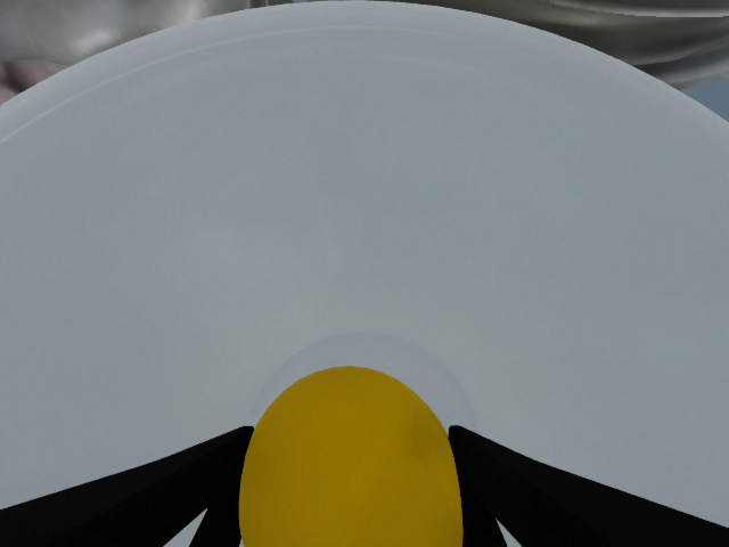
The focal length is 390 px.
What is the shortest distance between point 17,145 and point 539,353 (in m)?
0.126

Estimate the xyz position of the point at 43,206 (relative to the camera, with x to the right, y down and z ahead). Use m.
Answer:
(-0.062, -0.013, 0.076)

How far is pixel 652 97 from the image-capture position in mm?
72

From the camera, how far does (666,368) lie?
0.085m

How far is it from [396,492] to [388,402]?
0.020 m

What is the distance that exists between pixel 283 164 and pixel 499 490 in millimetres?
79

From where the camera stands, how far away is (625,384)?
9.3cm

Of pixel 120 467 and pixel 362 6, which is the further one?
pixel 120 467

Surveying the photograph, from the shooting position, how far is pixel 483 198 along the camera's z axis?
95mm

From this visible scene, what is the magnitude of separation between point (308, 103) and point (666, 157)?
71 millimetres

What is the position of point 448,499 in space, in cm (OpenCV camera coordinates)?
(1.7, 4.7, 8.1)

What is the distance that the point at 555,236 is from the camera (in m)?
0.092

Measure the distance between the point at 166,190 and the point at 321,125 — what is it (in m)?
0.037

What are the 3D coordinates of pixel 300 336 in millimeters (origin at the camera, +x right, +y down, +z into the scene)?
(-21, 20, 127)

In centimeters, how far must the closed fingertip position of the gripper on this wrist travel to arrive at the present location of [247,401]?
4.1

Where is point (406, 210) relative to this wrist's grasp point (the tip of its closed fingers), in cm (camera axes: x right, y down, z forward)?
(1.4, -6.1, 0.4)

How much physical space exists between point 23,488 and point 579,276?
0.429ft

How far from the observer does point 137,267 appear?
9.2 centimetres

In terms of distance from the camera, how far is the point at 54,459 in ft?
0.285

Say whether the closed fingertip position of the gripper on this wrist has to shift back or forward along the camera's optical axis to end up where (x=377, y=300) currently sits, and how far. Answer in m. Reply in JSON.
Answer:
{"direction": "forward", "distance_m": 0.025}

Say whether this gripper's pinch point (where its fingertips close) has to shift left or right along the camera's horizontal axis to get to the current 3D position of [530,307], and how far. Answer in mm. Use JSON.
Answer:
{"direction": "right", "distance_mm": 48}

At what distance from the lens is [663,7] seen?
70 millimetres

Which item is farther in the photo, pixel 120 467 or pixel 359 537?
pixel 120 467

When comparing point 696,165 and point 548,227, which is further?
point 548,227

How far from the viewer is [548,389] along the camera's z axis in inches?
4.29
